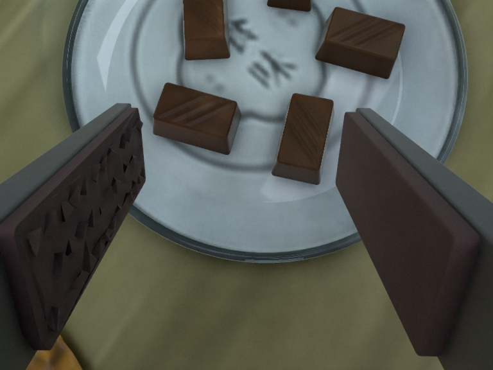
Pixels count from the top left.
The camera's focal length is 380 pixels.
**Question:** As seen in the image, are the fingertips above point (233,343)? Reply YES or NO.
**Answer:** YES.

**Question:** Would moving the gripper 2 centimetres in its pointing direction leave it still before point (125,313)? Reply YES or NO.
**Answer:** YES.

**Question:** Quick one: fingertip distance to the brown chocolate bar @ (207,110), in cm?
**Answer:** 7.3 centimetres.

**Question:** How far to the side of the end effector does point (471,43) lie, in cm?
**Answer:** Right by 11.4 centimetres.

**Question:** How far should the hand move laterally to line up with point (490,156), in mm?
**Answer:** Right by 117 millimetres.

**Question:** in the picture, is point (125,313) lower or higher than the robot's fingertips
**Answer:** Lower.

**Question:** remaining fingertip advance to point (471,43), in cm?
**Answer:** 11.6 centimetres.

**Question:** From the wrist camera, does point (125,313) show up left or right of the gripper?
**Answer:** Left.

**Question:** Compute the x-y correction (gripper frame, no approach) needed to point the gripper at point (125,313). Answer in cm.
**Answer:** Left by 5.2 centimetres and down by 9.1 centimetres.

